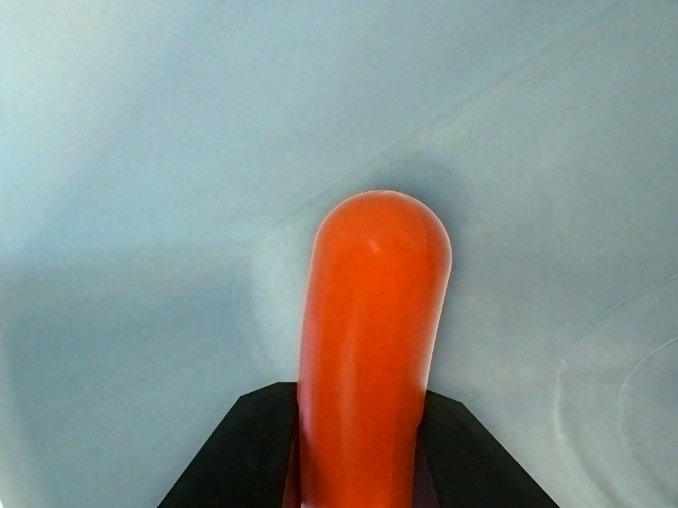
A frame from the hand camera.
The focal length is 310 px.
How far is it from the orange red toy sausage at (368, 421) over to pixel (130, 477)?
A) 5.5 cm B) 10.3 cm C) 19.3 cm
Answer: A
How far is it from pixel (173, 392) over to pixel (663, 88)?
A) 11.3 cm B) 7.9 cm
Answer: A
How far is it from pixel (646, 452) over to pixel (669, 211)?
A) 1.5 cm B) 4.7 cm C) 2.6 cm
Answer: B
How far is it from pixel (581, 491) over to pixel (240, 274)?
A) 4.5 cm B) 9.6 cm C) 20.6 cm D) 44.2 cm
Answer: B
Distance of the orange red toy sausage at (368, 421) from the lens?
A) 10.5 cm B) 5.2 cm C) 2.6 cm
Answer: B
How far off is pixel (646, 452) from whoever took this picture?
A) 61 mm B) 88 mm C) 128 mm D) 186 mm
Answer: A
